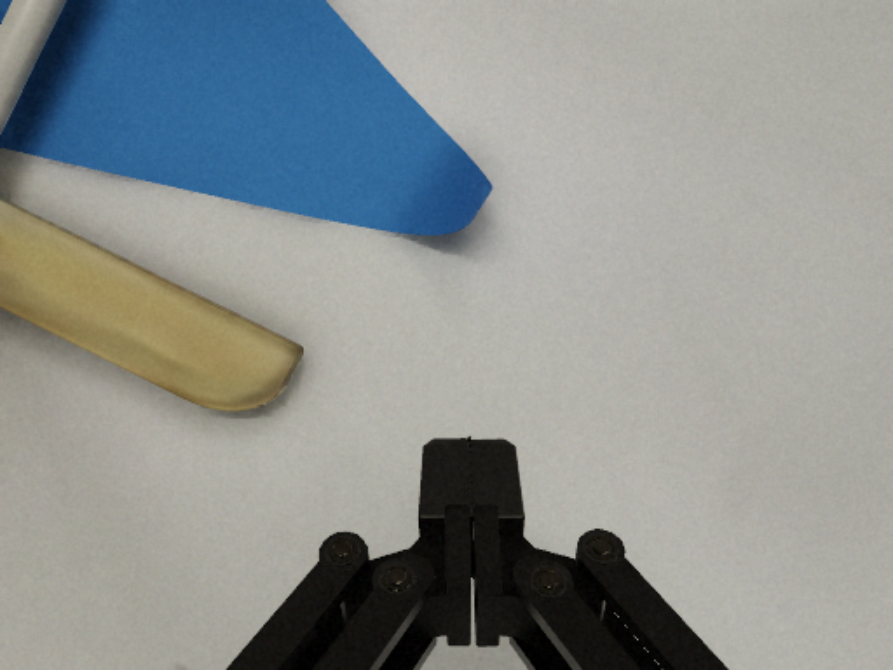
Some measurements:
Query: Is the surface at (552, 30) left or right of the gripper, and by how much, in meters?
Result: Right by 0.030 metres.
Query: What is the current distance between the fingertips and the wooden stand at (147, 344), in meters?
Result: 0.132 metres.
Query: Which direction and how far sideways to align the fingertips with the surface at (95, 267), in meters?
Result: Left by 0.112 metres.
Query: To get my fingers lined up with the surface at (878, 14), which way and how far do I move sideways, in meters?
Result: Right by 0.133 metres.
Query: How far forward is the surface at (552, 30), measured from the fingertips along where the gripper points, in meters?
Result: 0.150 metres.
